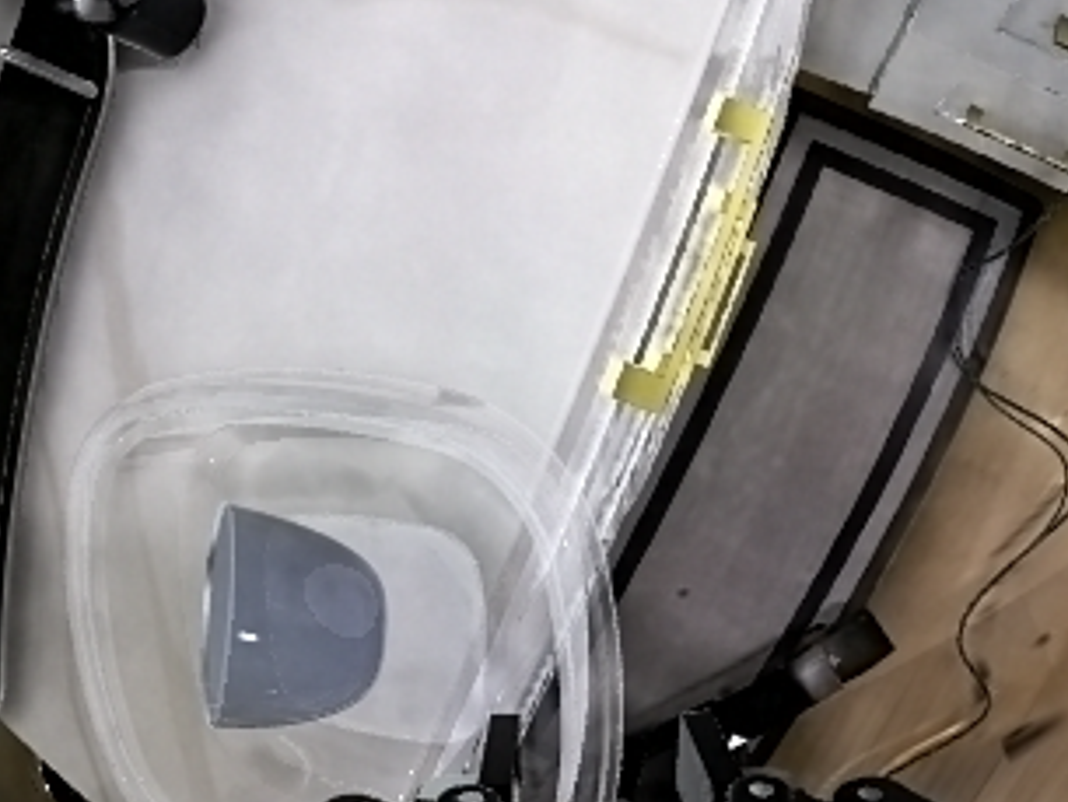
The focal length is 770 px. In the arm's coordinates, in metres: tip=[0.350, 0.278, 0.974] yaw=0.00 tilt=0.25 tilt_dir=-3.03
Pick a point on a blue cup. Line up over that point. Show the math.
Blue cup: pixel (320, 593)
Going straight down, the gripper lands at: (715, 407)
Offset right in the picture ≈ -0.073 m
Offset up in the picture ≈ 0.031 m, ignoring height (the point only appears below the landing spot because of the viewpoint)
Picture right, in the arm's axes = (cos(yaw), sin(yaw)) = (cos(0.00), sin(0.00)) = (1.000, 0.000)
Picture up, in the arm's axes = (-sin(yaw), cos(yaw)) = (0.000, 1.000)
Move = offset right × picture right + offset up × picture up = -0.073 × (1.000, 0.000) + 0.031 × (0.000, 1.000) = (-0.073, 0.031) m
Goal = tip + move = (0.350, 0.278) + (-0.073, 0.031) = (0.277, 0.309) m
Length of the move = √((-0.073)² + 0.031²) = 0.079 m
Lined up already (within 0.02 m)? 0.079 ≥ 0.02, so no
